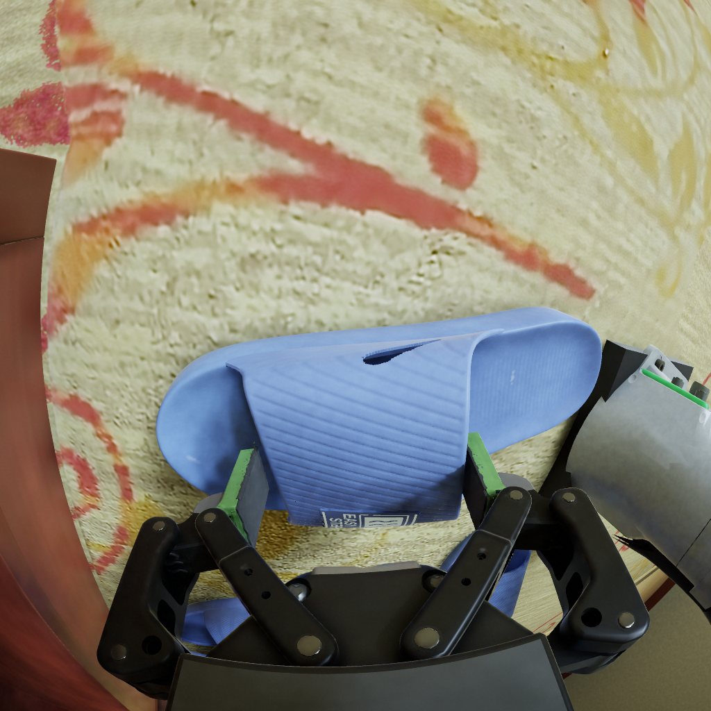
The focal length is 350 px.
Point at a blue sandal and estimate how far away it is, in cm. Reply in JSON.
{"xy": [369, 389], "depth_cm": 13.2}
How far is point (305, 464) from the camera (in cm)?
13.8
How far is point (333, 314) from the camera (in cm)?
18.3
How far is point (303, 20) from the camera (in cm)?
11.8
